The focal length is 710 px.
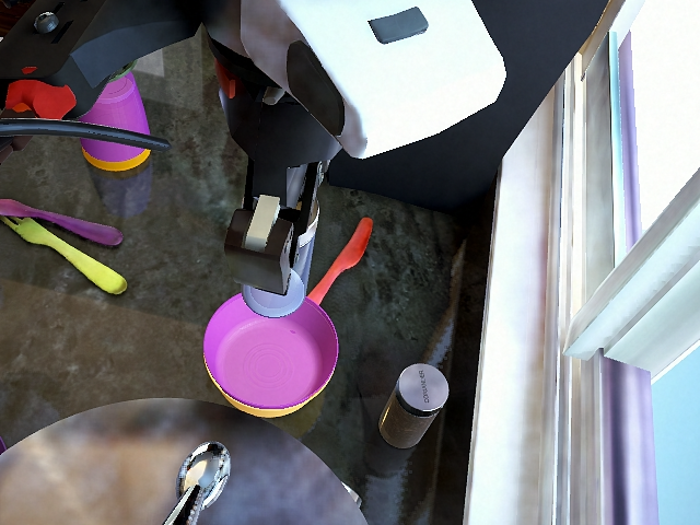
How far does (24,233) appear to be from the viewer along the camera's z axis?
71.7 centimetres

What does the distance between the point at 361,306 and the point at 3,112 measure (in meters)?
0.517

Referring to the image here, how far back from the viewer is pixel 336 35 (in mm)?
229

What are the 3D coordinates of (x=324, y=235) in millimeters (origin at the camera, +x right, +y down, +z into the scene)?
(-28, -29, 780)

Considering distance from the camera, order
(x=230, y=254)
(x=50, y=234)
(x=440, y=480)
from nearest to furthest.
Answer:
1. (x=230, y=254)
2. (x=440, y=480)
3. (x=50, y=234)

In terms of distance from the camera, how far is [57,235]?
72.8 centimetres

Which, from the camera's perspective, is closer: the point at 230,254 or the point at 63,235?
the point at 230,254

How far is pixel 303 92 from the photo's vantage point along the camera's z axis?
0.244 m

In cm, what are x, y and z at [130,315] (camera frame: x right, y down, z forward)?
(-21.3, 5.2, 69.0)

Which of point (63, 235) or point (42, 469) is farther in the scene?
point (63, 235)

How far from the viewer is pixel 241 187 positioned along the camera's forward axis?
800 millimetres

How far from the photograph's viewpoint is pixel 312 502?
283 mm

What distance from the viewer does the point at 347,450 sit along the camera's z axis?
648 mm

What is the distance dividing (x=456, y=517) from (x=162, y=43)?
49.9 centimetres

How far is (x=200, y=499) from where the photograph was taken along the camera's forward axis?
0.267 m

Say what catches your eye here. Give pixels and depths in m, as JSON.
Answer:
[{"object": "purple utensil", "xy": [19, 211], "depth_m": 0.727}, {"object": "lime green utensil", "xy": [96, 269], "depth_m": 0.707}, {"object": "spice jar", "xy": [398, 433], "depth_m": 0.630}, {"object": "red orange utensil", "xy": [348, 256], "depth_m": 0.763}]

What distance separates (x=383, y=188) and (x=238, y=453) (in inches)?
21.77

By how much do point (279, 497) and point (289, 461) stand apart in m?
0.017
